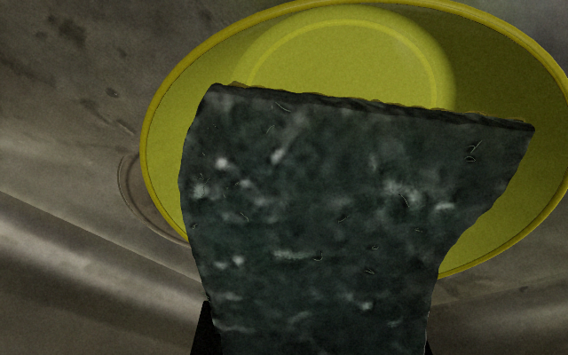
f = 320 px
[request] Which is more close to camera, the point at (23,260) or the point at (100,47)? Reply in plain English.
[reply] The point at (100,47), I think.
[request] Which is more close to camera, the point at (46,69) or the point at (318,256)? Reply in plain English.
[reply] The point at (318,256), I think.
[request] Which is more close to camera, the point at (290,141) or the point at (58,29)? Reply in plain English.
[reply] The point at (290,141), I think.
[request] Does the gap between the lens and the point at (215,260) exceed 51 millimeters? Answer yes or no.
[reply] Yes
